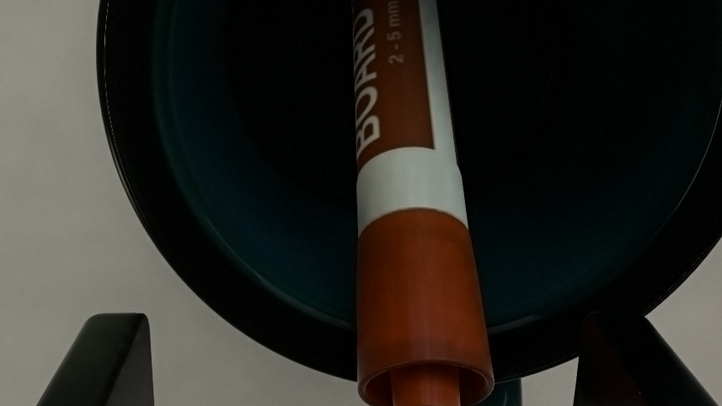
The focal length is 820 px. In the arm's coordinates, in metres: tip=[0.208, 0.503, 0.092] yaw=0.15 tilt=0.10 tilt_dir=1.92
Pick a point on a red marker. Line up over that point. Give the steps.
Red marker: pixel (400, 117)
Spot straight below the gripper: (360, 326)
Offset right in the image ≈ 0.007 m
Offset up in the image ≈ 0.027 m
Image right, in the arm's axes = (cos(yaw), sin(yaw)) = (cos(0.15), sin(0.15)) = (0.989, 0.149)
Image up, in the arm's axes = (-sin(yaw), cos(yaw)) = (-0.149, 0.989)
Move = offset right · image right + offset up · image up = 0.007 · (0.989, 0.149) + 0.027 · (-0.149, 0.989) = (0.003, 0.028) m
Goal = tip + move = (0.208, 0.503) + (0.003, 0.028) = (0.211, 0.531) m
Distance to move = √(0.003² + 0.028²) = 0.028 m
Lined up before the move (within 0.02 m)? 0.028 ≥ 0.02, so no
